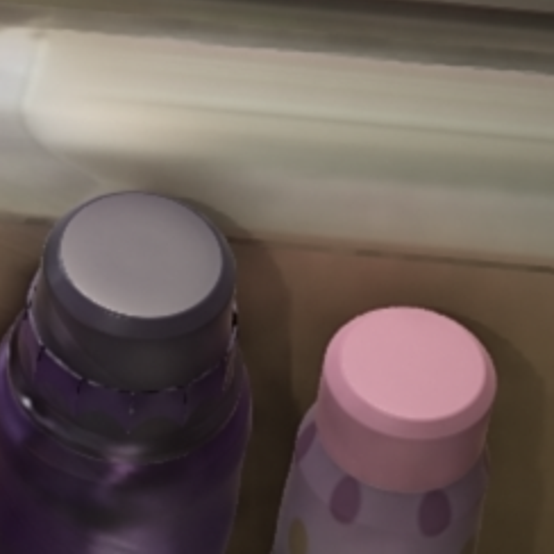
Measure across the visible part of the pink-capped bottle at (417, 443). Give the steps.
True size ≈ 6.9 cm
Edge pixels: (302, 423), (490, 456)
Size in pixels = √((490 − 302)² + (456 − 423)²) = 191 px
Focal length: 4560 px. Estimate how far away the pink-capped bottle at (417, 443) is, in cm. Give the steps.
Distance = focal length × true size ÷ size in pixels = 4560 × 6.9 ÷ 191 = 164.7 cm
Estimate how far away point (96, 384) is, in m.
1.61
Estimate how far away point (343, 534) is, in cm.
165.9
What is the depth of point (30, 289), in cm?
164.2
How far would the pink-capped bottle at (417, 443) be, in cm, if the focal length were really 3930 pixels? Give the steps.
Distance = focal length × true size ÷ size in pixels = 3930 × 6.9 ÷ 191 = 142.0 cm
